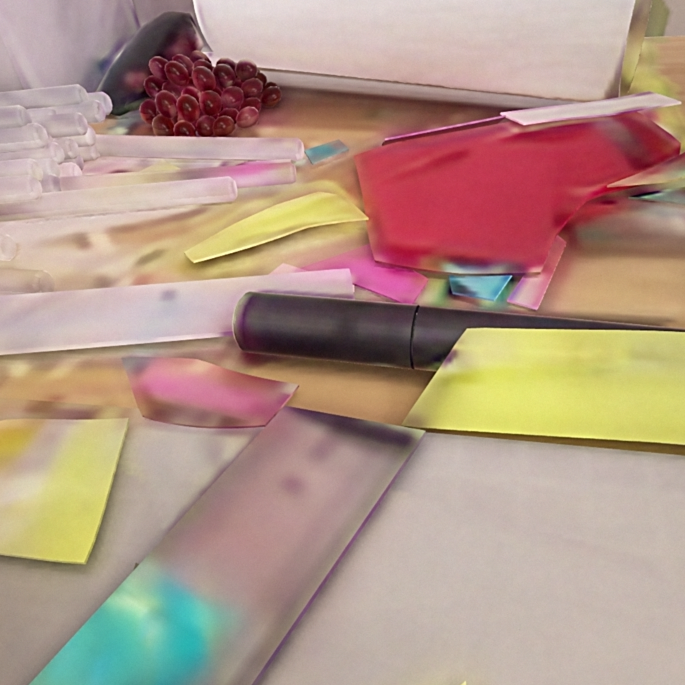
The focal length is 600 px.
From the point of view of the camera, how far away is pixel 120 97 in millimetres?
239

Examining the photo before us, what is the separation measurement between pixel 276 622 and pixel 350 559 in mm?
14

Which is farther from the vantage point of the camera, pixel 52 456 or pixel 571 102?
pixel 571 102

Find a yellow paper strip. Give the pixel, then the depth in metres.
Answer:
(643,393), 0.094 metres

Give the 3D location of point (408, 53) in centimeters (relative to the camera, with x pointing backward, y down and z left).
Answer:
(-21.4, -10.0, -2.4)

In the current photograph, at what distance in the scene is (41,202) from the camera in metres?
0.182

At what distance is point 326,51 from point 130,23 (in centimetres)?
9.9

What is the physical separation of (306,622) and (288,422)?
0.035 metres

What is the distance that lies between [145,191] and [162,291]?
0.170ft

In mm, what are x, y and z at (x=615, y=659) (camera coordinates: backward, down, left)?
(-71, 40, -34)

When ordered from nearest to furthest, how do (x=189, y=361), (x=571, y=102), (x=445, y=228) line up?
(x=189, y=361), (x=445, y=228), (x=571, y=102)

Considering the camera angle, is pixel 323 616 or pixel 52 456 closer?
pixel 323 616

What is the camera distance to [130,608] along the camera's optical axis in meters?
0.082

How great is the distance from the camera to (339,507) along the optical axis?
0.090 metres

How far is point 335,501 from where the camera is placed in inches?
3.60

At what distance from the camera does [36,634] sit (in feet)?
0.277

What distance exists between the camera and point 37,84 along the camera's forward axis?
22.5cm

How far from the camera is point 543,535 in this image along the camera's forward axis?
0.085 meters
